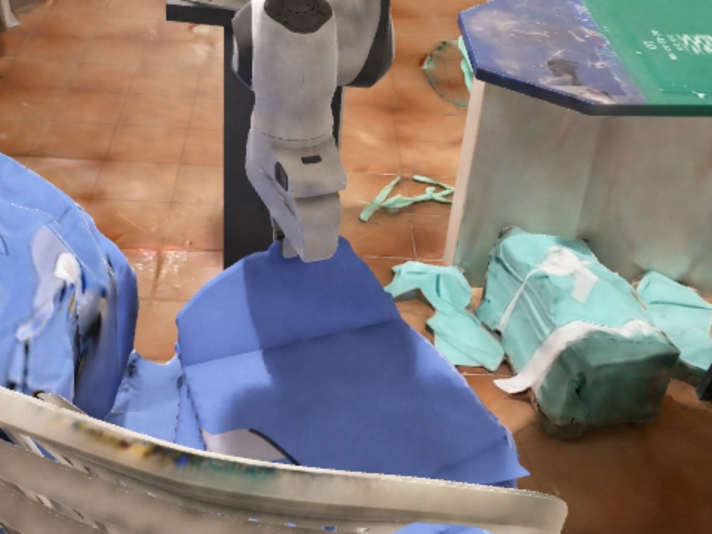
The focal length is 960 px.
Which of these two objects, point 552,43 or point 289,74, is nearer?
point 289,74

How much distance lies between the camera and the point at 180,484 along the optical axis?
50.5cm

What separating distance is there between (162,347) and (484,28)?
1.009 m

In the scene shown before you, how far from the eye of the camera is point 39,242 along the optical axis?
97.2 cm

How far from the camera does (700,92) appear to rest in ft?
3.962

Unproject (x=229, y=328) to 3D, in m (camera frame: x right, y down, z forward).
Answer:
(-0.146, 0.071, 1.104)

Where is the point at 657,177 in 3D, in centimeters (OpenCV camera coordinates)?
(66.1, -19.7, 210.8)

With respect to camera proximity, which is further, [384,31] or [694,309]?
[694,309]

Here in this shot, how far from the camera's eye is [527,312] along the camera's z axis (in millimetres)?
2006

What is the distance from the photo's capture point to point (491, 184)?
210.4 cm

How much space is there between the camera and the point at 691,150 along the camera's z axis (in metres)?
2.072

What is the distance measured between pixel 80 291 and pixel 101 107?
198.3 centimetres

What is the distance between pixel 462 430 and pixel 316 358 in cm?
19.0

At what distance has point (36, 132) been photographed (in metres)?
2.696

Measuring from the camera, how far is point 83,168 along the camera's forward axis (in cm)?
256.0

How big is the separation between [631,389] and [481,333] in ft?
1.208

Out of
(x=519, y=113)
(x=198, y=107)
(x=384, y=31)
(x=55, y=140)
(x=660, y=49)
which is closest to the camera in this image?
(x=384, y=31)

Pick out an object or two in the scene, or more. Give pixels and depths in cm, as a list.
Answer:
- mint green fabric strips (398, 202): 250.9 cm
